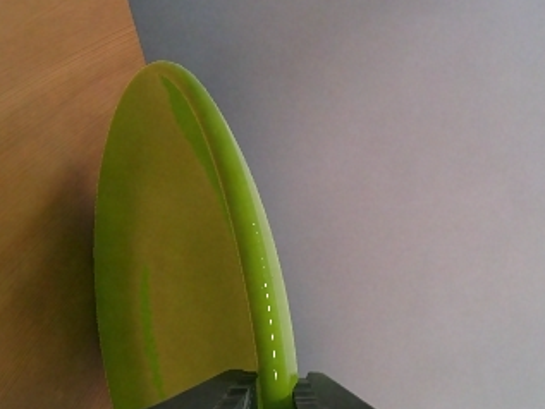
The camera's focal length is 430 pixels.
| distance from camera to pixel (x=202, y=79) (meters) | 0.29 |
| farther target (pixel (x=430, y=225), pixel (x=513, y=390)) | pixel (x=513, y=390) |
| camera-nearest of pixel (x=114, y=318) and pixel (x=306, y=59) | pixel (x=114, y=318) |
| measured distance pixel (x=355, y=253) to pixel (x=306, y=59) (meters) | 0.16 |
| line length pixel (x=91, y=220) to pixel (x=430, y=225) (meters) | 0.23 |
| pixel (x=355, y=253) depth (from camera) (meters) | 0.34 |
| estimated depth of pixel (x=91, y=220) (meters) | 0.18 |
